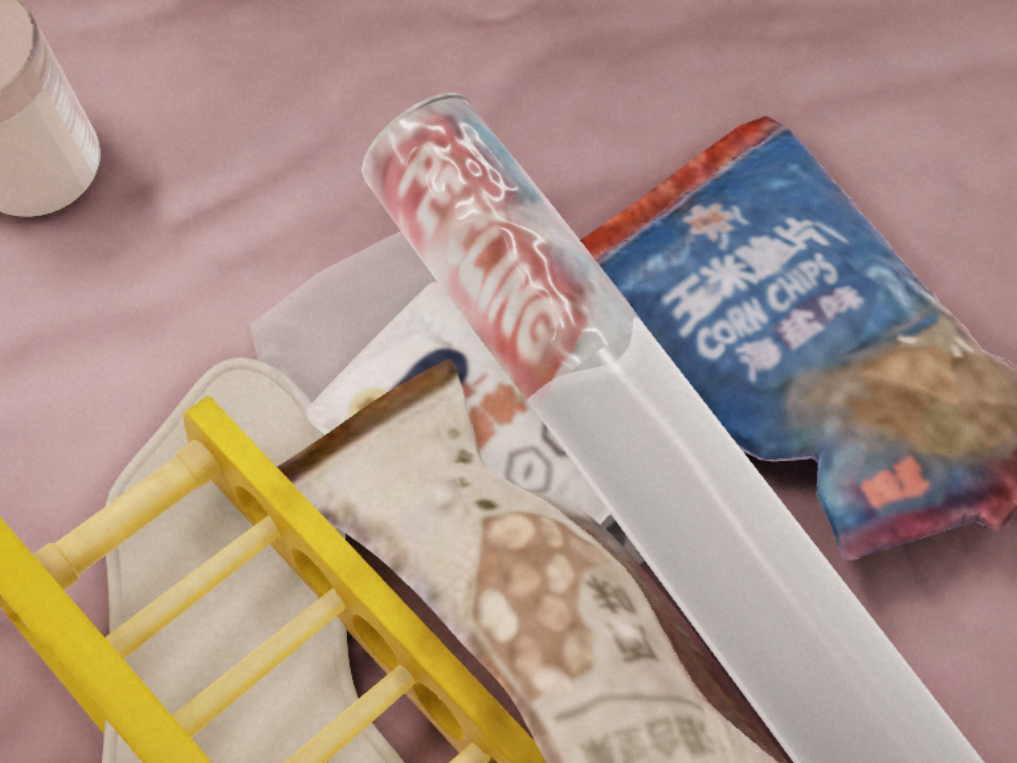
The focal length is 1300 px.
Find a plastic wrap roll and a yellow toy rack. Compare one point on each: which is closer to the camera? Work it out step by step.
Plastic wrap roll: at (589, 404), depth ≈ 40.5 cm
Yellow toy rack: at (74, 648), depth ≈ 34.1 cm
Comparison: 34.1 < 40.5
Answer: yellow toy rack
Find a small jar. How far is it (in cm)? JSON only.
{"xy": [48, 131], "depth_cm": 45.6}
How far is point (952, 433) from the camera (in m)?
0.415
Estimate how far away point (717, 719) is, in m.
0.379
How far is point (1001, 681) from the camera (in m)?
0.428
